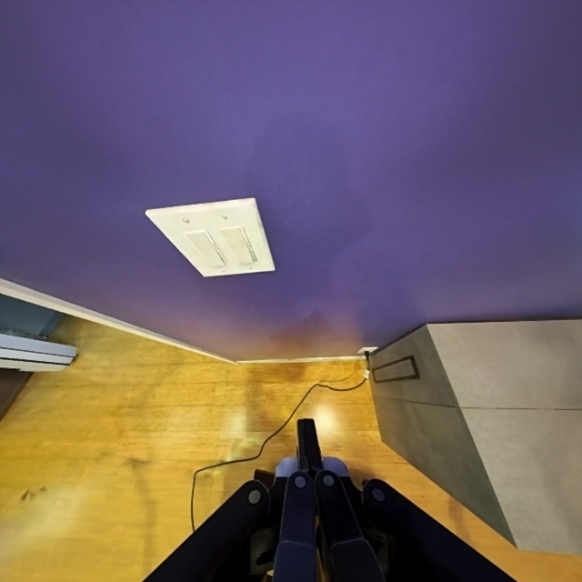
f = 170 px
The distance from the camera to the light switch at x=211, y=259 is 25.3 cm.
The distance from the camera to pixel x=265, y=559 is 6.1 cm.
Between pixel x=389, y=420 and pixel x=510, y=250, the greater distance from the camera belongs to pixel x=389, y=420.
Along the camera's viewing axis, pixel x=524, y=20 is 9.7 cm out.
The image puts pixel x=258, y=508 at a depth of 6.2 cm.
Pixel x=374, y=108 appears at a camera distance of 12.6 cm.
